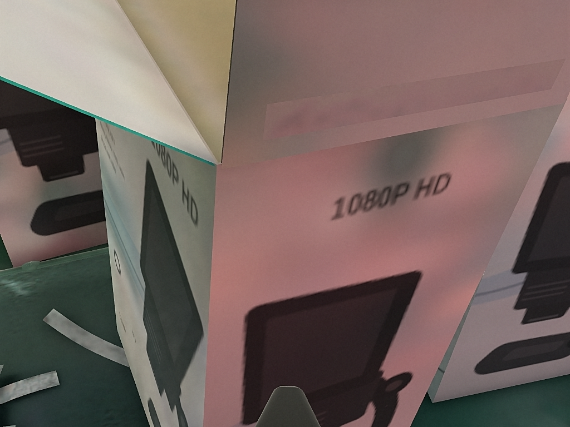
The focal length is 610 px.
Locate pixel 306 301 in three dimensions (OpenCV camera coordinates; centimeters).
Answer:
(0.7, 2.7, 18.7)

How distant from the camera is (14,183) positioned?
0.385 m

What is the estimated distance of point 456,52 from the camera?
144mm

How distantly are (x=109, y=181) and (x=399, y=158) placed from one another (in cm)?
16.3

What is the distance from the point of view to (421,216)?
184 mm

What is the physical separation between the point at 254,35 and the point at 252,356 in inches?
4.33

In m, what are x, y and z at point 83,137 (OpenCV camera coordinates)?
(-0.126, -0.047, 0.383)

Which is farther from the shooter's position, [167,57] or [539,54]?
[167,57]

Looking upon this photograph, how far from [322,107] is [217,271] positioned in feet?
0.170

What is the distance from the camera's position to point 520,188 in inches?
7.85

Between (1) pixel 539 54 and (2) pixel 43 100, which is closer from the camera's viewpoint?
(1) pixel 539 54

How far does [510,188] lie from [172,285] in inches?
4.50

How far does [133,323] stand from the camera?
311 millimetres

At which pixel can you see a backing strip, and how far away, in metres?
(15, 390), 0.356 metres

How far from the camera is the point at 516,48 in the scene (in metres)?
0.153

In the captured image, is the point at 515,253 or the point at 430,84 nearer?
the point at 430,84

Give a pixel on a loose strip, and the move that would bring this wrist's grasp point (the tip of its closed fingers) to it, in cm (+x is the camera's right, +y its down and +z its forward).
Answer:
[53,318], offset (-14.7, 3.1, 27.8)

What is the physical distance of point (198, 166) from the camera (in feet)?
0.487

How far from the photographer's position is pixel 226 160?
0.135 metres
